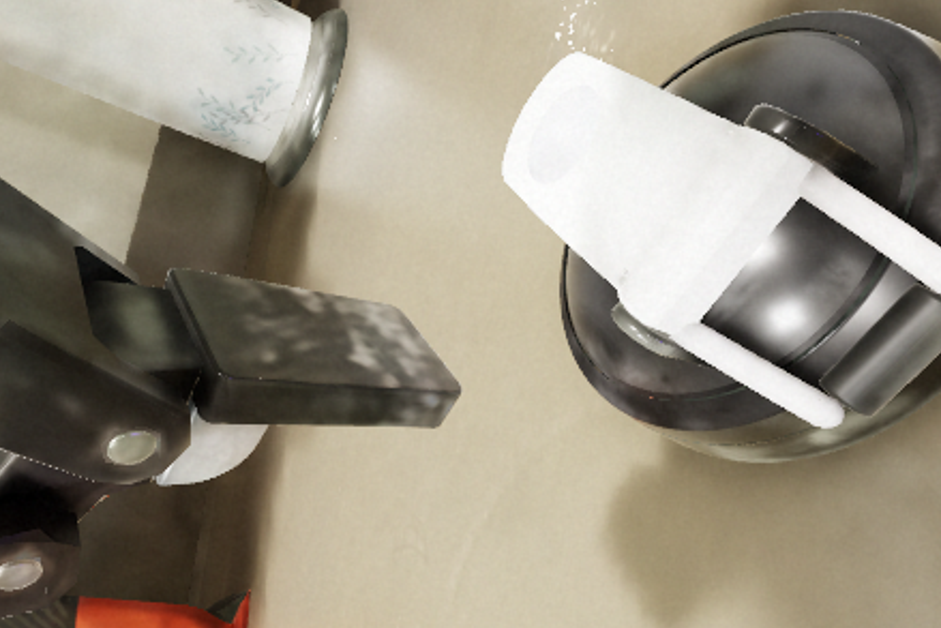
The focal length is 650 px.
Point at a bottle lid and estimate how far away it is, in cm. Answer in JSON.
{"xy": [854, 213], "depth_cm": 10.1}
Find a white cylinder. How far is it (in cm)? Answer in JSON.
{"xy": [148, 39], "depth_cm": 46.3}
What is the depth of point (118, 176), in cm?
60.9
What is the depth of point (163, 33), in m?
0.464
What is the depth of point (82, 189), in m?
0.586
